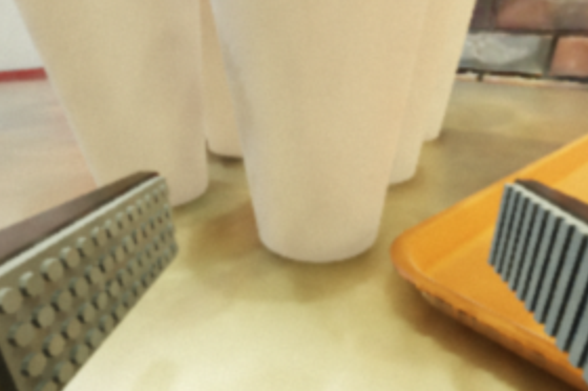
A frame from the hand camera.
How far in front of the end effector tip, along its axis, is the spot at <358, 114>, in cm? That'd be 3.4 cm.
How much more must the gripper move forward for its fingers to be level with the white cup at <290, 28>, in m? The white cup at <290, 28>: 0.026 m.
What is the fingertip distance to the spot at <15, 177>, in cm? Distance is 25.1 cm.
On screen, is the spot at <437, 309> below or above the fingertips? The spot at <437, 309> appears below the fingertips in the photo.
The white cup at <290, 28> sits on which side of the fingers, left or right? The answer is left.
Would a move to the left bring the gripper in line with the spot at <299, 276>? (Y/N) Y
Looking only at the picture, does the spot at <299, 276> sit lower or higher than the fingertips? The spot at <299, 276> is lower in the picture.
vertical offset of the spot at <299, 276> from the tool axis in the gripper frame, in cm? Shift 4.3 cm down.
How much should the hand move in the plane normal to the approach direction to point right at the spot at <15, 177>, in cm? Move 20.9 cm left and 2.7 cm down.
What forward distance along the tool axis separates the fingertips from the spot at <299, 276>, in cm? Still 3.4 cm.
